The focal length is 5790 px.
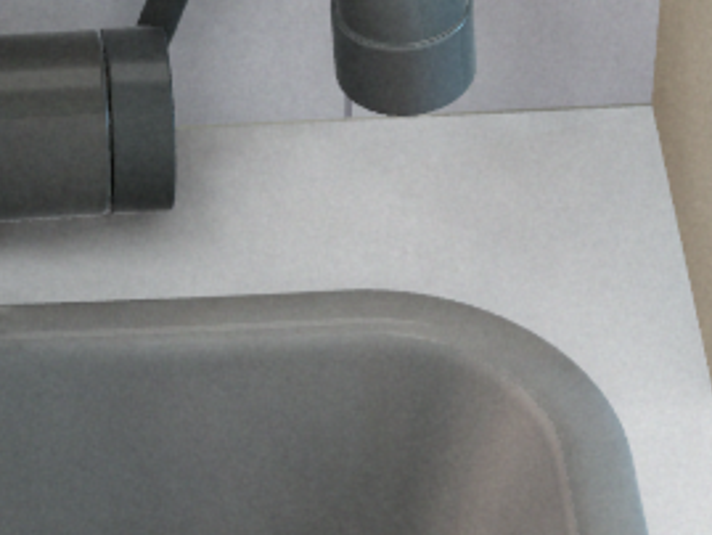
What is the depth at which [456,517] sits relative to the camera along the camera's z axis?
98.5 cm

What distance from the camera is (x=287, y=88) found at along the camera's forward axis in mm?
1006

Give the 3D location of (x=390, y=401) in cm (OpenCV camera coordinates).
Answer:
(0.6, 2.3, 97.6)

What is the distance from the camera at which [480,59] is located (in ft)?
3.300

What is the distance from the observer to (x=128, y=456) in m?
0.980

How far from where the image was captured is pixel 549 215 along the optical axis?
99.6cm

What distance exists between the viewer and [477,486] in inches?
38.48

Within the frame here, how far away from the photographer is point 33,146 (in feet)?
3.132

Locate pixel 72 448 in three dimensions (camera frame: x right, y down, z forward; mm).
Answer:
(-48, 31, 977)

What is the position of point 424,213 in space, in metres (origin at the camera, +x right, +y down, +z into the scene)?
(0.012, -0.009, 0.995)

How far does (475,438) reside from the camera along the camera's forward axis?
3.192ft

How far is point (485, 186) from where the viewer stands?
1001mm
